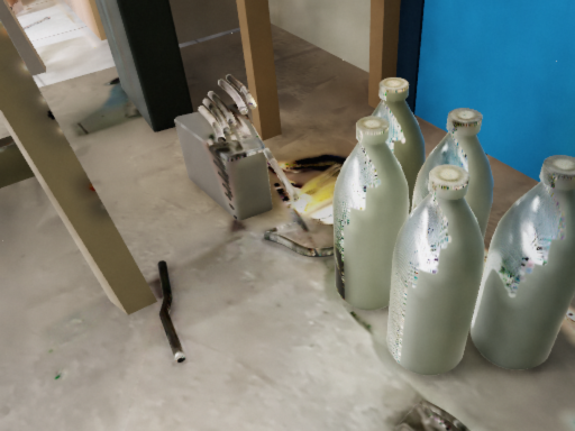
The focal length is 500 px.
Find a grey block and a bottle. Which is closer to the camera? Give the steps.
Grey block: at (213, 164), depth: about 78.8 cm
Bottle: at (437, 250), depth: about 45.5 cm
Compare the depths: 45.5 < 78.8
Answer: bottle
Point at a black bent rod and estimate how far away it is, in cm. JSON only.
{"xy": [175, 348], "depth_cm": 61.2}
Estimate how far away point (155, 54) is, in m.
0.975
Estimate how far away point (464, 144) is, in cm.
52.2
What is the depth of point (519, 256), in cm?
47.1
